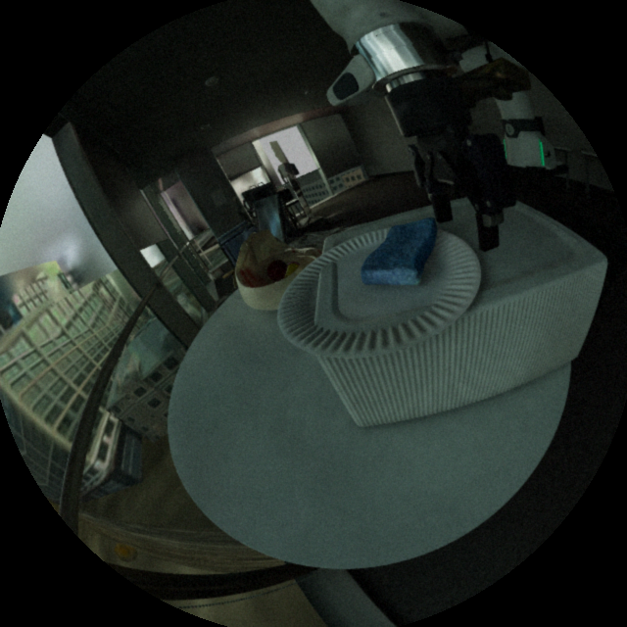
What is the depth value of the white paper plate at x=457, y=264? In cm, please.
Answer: ~18.5 centimetres
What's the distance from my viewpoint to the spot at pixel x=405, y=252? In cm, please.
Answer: ~21.4 centimetres
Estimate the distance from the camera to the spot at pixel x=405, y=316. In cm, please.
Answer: ~16.9 centimetres
